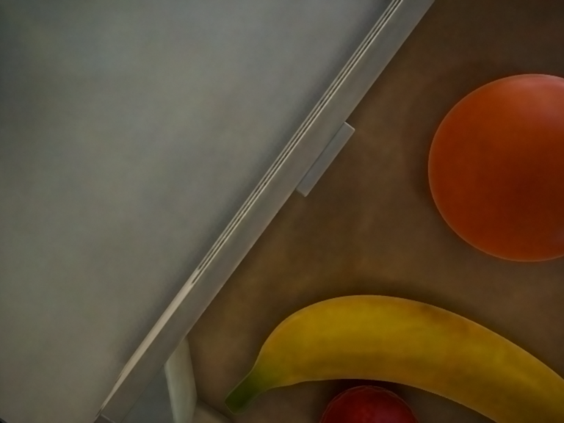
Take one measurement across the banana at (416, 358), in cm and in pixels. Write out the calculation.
Actual span ≈ 12.4 cm
Edges: (259, 353), (541, 362)
Span in pixels = √((541 − 259)² + (362 − 353)²) = 282 px
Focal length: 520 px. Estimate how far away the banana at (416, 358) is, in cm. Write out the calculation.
Depth = focal length × actual span ÷ span in pixels = 520 × 12.4 ÷ 282 = 22.9 cm
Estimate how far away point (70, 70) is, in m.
0.233
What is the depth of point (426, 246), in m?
0.245
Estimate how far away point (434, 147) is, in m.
0.204
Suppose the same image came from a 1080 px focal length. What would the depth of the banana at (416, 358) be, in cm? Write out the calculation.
Depth = focal length × actual span ÷ span in pixels = 1080 × 12.4 ÷ 282 = 47.5 cm
